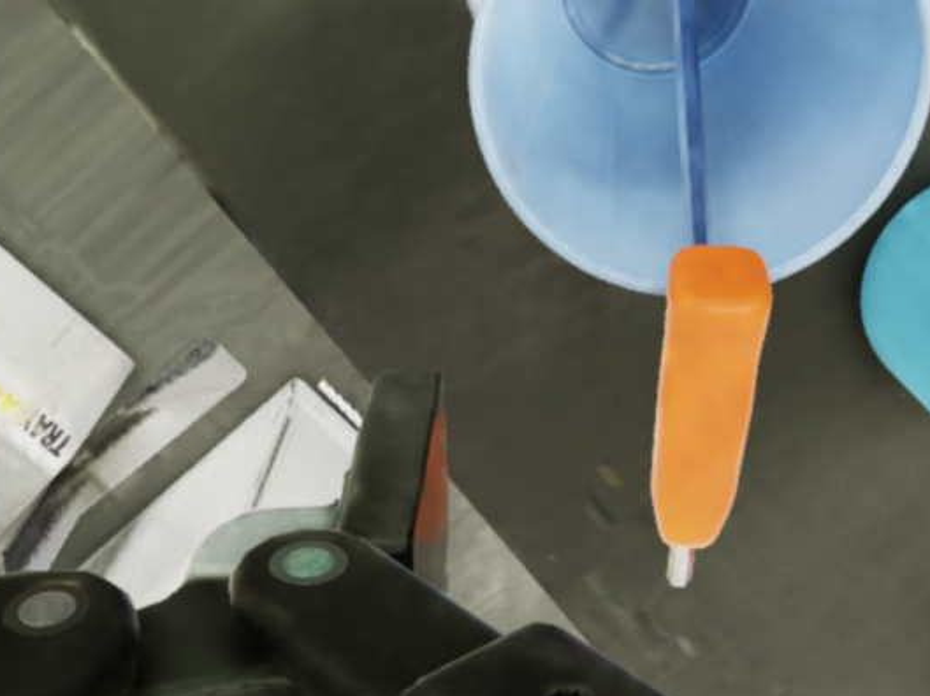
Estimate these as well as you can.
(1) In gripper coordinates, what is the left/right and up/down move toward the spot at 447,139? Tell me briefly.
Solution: Move the gripper 61 mm left and 37 mm down.
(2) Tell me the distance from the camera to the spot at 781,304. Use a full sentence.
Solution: The distance from the camera to the spot at 781,304 is 437 mm.
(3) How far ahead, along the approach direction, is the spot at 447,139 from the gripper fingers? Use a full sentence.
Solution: Depth-wise, along the approach, the spot at 447,139 lies in front of the fingers by 257 mm.
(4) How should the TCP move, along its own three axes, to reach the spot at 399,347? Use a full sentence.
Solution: It's 79 mm left, 103 mm down and 257 mm forward in the gripper's frame.
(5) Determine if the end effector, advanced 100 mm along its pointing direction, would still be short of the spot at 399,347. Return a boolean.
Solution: true
